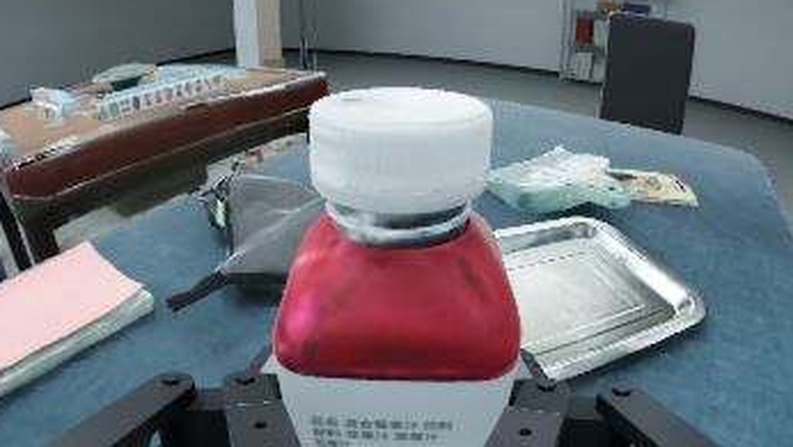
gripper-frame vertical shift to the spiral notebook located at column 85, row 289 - 4.0 centimeters down
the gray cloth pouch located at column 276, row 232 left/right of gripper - left
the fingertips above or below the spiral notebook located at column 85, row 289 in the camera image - below
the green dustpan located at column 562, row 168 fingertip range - 44.1 centimeters
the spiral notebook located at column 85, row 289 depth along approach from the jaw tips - 18.2 centimeters
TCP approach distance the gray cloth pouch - 23.6 centimeters
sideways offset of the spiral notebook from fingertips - 27.5 centimeters to the left
